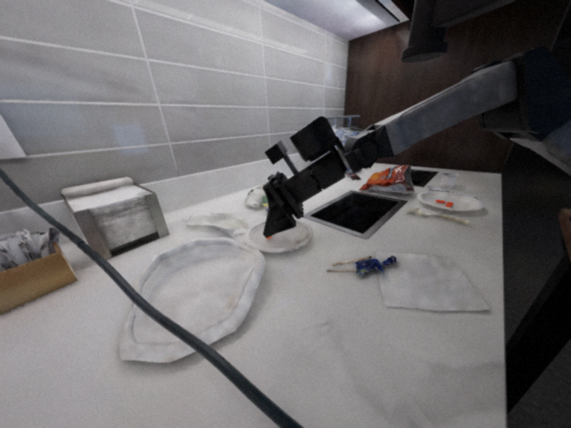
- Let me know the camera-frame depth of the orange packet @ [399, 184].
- 62.7 centimetres, roughly.
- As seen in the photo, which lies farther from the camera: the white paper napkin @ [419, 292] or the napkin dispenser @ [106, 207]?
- Probably the napkin dispenser.
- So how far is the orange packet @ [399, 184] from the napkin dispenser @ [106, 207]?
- About 75.8 centimetres, straight-line.
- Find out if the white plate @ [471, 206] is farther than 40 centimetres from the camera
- Yes
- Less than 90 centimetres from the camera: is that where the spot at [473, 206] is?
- Yes
